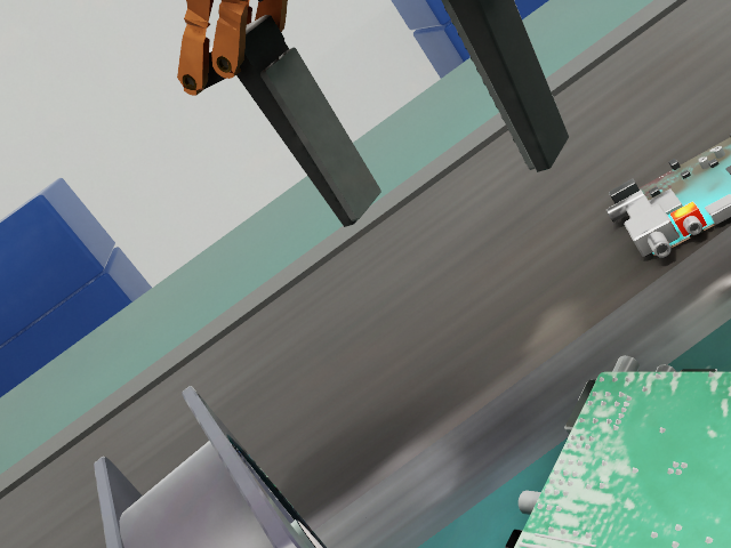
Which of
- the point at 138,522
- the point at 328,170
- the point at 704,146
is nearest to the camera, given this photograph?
the point at 138,522

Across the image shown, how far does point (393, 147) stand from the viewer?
105.1 cm

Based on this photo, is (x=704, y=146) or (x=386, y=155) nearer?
(x=704, y=146)

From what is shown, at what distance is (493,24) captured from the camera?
0.816ft

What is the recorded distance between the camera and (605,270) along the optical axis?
1.596 ft

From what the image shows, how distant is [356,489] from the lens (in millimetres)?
450

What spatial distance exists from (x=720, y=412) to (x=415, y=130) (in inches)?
30.88

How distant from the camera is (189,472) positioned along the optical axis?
0.725ft

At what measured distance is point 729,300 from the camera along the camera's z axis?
38.2cm

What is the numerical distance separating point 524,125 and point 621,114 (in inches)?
17.98

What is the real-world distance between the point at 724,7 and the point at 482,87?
0.329 metres

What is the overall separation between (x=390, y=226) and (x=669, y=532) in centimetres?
54.6

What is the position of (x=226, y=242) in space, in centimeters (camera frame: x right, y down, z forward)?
(-18.8, -4.3, 118.3)

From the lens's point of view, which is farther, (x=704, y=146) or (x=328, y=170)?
(x=704, y=146)

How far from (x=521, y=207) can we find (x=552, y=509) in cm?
36.0

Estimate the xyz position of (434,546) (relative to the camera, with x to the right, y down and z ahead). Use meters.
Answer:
(0.029, 0.113, 0.362)

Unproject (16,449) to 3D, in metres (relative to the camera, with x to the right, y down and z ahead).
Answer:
(-0.371, 0.186, 0.926)

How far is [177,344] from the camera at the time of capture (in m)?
0.888

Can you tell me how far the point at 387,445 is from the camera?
0.469 meters

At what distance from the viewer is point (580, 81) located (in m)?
0.829

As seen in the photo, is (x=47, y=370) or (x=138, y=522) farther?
(x=47, y=370)

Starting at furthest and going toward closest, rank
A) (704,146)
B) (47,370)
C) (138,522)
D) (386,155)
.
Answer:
(47,370) → (386,155) → (704,146) → (138,522)
